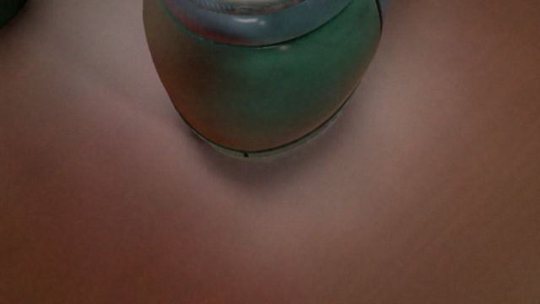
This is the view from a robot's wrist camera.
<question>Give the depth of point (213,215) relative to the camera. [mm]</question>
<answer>roughly 218 mm</answer>
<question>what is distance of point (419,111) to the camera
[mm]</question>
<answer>roughly 222 mm</answer>
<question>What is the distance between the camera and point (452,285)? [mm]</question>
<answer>roughly 214 mm</answer>
